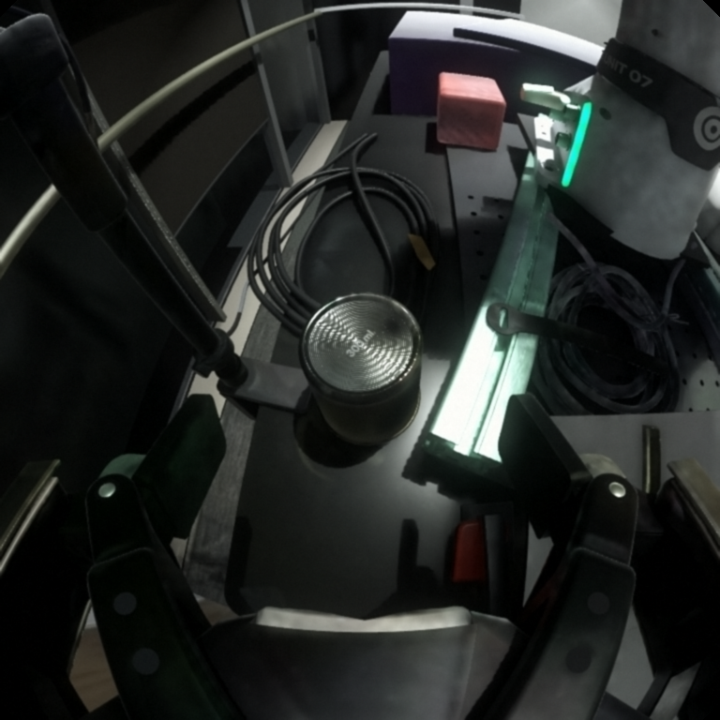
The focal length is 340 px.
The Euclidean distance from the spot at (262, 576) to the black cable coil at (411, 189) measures 0.338 meters.
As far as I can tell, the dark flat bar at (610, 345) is 0.169 meters from the camera.
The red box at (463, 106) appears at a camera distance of 0.285 meters.
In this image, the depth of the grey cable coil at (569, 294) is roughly 0.199 meters.
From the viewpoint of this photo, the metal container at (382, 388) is 0.145 meters away.
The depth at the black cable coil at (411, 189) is 0.300 meters.
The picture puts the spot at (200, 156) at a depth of 0.999 meters.
